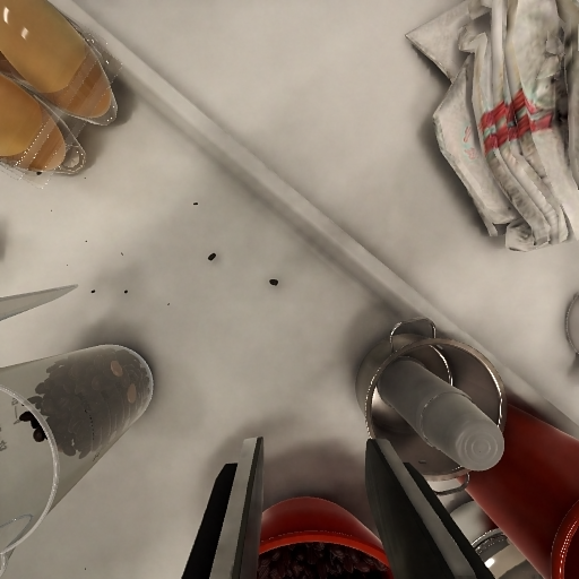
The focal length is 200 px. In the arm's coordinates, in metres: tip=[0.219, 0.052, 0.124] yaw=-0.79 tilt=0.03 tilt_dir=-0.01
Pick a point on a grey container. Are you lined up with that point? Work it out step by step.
Grey container: pixel (416, 396)
Spot straight below the gripper: (297, 358)
Error right in the picture ≈ 0.075 m
Error up in the picture ≈ -0.010 m
Picture right, in the arm's axes = (cos(yaw), sin(yaw)) = (cos(-0.79), sin(-0.79)) = (0.704, -0.710)
Picture up, in the arm's axes = (-sin(yaw), cos(yaw)) = (0.710, 0.704)
Move = error right × picture right + error up × picture up = 0.075 × (0.704, -0.710) + (-0.010) × (0.710, 0.704) = (0.046, -0.060) m
Goal = tip + move = (0.219, 0.052) + (0.046, -0.060) = (0.265, -0.008) m
Length of the move = √(0.046² + (-0.060)²) = 0.076 m
Lined up (within 0.02 m)? 0.076 ≥ 0.02, so no
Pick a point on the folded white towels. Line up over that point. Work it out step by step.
Folded white towels: pixel (503, 65)
Spot straight below the gripper: (297, 358)
Error right in the picture ≈ 0.126 m
Error up in the picture ≈ 0.200 m
Picture right, in the arm's axes = (cos(yaw), sin(yaw)) = (cos(-0.79), sin(-0.79)) = (0.704, -0.710)
Picture up, in the arm's axes = (-sin(yaw), cos(yaw)) = (0.710, 0.704)
Move = error right × picture right + error up × picture up = 0.126 × (0.704, -0.710) + 0.200 × (0.710, 0.704) = (0.231, 0.051) m
Goal = tip + move = (0.219, 0.052) + (0.231, 0.051) = (0.450, 0.103) m
Length of the move = √(0.231² + 0.051²) = 0.237 m
Lined up before moving (within 0.02 m)? 0.237 ≥ 0.02, so no
